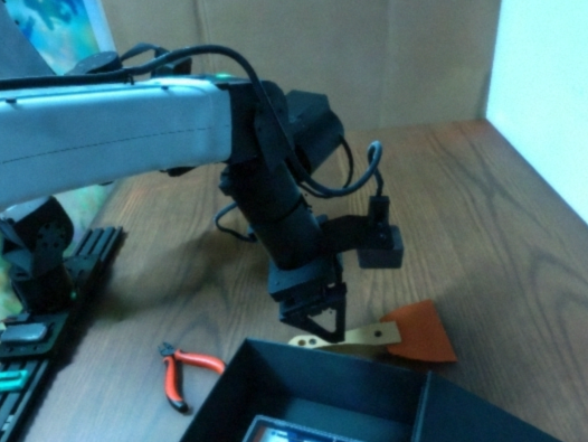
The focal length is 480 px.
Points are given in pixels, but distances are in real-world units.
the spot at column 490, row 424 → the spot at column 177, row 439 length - 0.301 m
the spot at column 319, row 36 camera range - 1.025 m
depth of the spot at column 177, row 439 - 0.479 m
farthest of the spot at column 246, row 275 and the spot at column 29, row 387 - The spot at column 246, row 275
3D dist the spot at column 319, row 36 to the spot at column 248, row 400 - 0.781 m
